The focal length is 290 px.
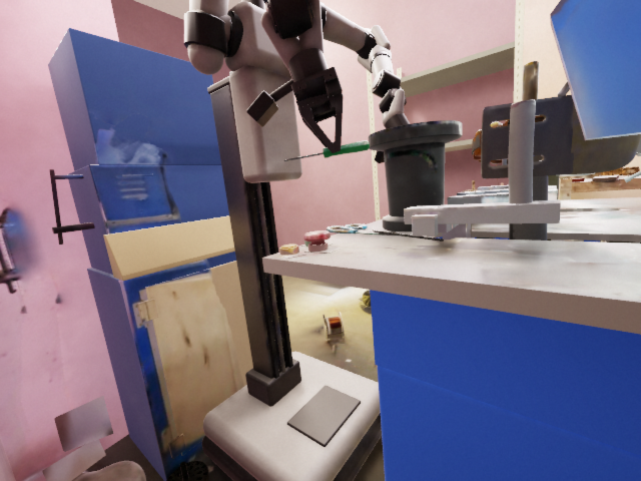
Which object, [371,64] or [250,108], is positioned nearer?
[250,108]

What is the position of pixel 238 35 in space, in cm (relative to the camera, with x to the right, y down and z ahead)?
(-18.9, -47.4, 66.7)

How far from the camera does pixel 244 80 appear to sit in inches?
28.18

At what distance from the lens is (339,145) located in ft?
1.458

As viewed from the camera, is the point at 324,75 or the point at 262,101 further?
the point at 262,101

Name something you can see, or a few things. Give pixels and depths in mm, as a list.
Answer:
- blue handled scissors (352,229): 545 mm
- black round spool (403,151): 491 mm
- green screwdriver (354,145): 447 mm

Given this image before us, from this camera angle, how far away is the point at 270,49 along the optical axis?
2.339 feet

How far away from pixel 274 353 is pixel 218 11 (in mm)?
947

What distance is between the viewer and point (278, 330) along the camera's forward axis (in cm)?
97.5

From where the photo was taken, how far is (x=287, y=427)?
2.879 ft

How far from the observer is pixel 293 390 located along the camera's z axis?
103.6 centimetres

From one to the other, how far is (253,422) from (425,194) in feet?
2.837

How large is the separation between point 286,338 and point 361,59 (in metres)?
0.988

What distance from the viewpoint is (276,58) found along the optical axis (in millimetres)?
732

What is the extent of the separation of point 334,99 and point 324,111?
0.022 m

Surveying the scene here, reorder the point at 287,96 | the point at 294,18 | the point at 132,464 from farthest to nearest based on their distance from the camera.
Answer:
the point at 132,464
the point at 287,96
the point at 294,18

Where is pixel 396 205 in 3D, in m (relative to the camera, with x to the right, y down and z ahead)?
(0.138, -0.063, 0.526)

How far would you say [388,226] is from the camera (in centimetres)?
53.6
